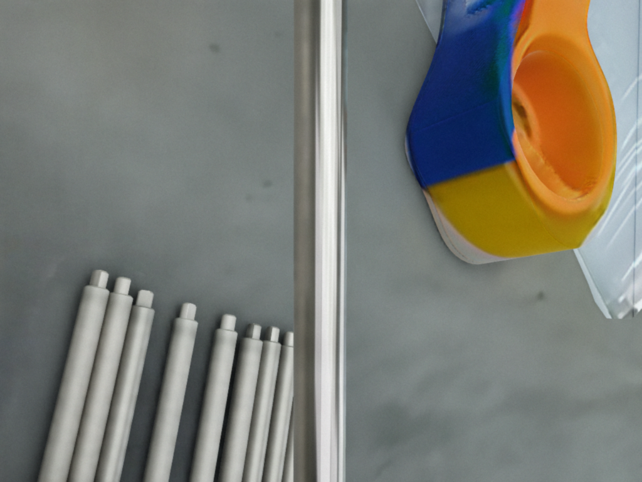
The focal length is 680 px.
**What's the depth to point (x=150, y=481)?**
Depth: 21.2 centimetres.

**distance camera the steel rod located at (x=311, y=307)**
I'd estimate 9.8 centimetres.

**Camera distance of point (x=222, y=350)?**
Estimated at 23.3 centimetres.

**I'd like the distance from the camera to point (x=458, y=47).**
Its depth is about 31.9 centimetres.

